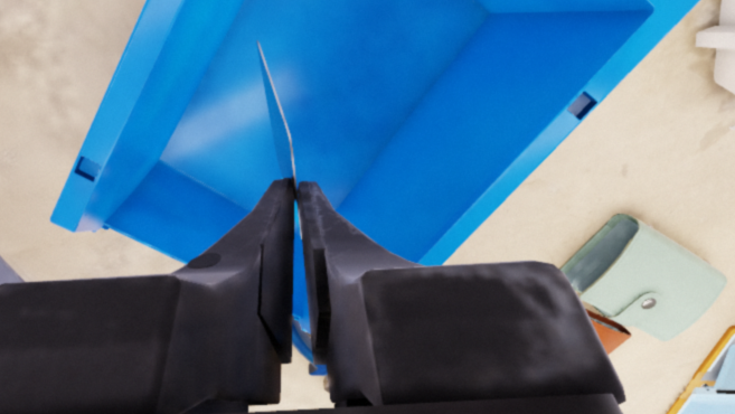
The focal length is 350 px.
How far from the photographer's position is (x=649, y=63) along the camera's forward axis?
0.264m

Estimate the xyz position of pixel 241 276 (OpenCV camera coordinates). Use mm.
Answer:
(-24, 12, 62)

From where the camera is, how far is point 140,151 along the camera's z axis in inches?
6.05

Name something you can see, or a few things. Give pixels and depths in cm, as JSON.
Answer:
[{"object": "yellow card holder", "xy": [705, 410], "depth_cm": 45.9}, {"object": "green card holder", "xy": [618, 265], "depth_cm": 31.0}]

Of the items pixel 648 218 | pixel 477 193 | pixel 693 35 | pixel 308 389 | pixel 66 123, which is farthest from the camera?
pixel 308 389

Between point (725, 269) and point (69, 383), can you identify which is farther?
point (725, 269)

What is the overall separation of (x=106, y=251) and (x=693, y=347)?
552 millimetres

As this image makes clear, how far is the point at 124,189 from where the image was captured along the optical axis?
0.169 meters

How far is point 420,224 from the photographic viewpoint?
0.176m

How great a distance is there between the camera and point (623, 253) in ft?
1.007

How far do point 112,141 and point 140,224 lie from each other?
0.090 m

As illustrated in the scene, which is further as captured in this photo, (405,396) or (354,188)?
(354,188)

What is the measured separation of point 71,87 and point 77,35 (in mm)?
35

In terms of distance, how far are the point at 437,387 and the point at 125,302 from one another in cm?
3.0

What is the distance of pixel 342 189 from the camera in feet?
0.848

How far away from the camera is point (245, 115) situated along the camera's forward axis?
217 mm

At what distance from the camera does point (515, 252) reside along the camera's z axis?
0.326 m

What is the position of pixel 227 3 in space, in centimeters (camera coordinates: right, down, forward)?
(-6.9, -9.9, 15.0)
